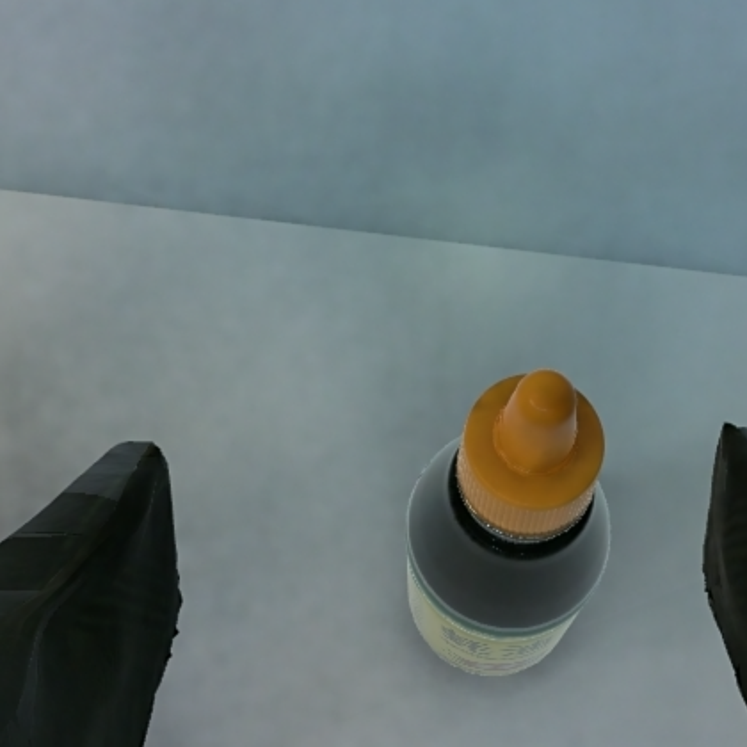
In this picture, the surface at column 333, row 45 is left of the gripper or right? left
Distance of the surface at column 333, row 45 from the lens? 12.8 in
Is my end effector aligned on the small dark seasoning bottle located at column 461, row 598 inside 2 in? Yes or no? no
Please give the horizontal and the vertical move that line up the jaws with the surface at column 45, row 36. 4.8 in to the left / 0.7 in up
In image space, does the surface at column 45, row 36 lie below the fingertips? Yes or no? no
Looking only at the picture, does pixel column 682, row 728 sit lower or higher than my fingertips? lower
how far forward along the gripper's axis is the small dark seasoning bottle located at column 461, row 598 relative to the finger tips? 4.3 in
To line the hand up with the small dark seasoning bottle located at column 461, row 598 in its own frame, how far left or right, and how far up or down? 0.3 in to the right / 4.1 in down
